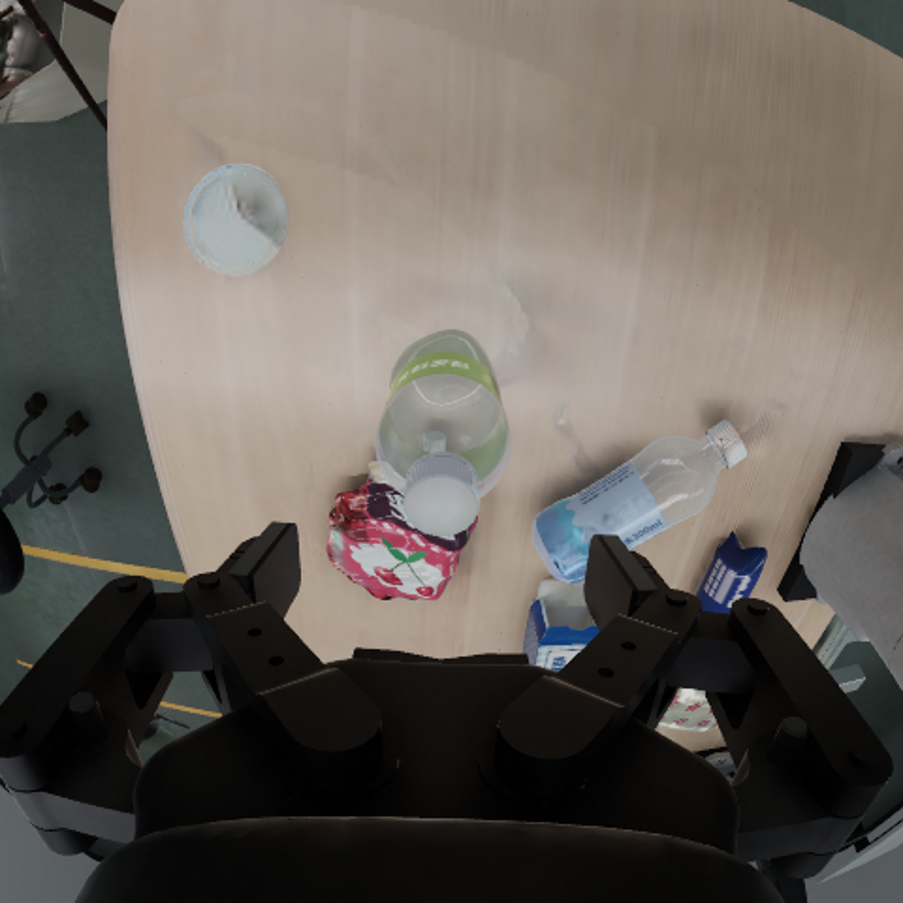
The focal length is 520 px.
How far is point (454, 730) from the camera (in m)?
0.067
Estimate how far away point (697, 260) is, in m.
0.302
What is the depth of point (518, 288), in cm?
31.4
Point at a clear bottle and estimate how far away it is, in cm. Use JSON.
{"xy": [469, 422], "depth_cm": 22.2}
